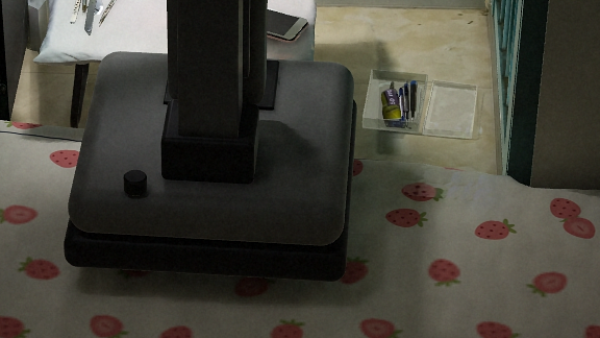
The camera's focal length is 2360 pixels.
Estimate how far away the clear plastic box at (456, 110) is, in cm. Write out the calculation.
Real span ≈ 9.5 cm
Opposite edges: (427, 107), (474, 113)
Span in the image = sqrt((474 - 427)^2 + (113 - 107)^2) = 47 px
Distance = focal length * real span / span in the image = 2360 * 9.5 / 47 = 477.0 cm
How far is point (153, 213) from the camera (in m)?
4.009
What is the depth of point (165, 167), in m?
4.030
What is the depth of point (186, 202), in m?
4.006
